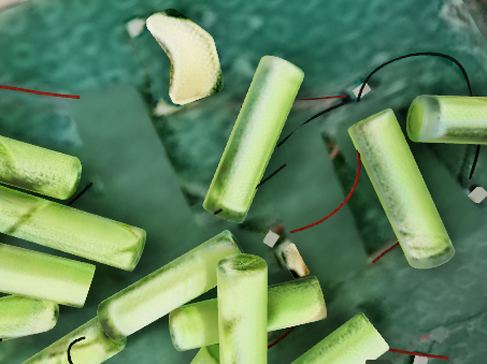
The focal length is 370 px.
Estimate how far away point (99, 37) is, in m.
0.13
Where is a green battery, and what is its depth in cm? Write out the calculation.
Position in the image: (242, 336)
Edge pixels: (219, 339), (266, 339)
Apparent size = 266 - 219 = 47 px
Actual size: about 1.4 cm
Distance = focal length * actual size / apparent size = 370 * 1.4 / 47 = 11.0 cm
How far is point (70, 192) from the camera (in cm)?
12.6
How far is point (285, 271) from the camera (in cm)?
13.5
